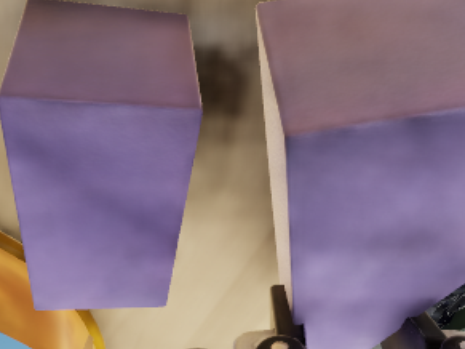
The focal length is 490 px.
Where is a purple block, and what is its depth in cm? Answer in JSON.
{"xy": [66, 82], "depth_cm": 9.2}
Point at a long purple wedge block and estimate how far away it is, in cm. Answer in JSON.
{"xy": [446, 95], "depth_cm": 7.6}
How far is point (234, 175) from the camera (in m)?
0.164
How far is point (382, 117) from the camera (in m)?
0.075
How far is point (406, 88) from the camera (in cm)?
7.8
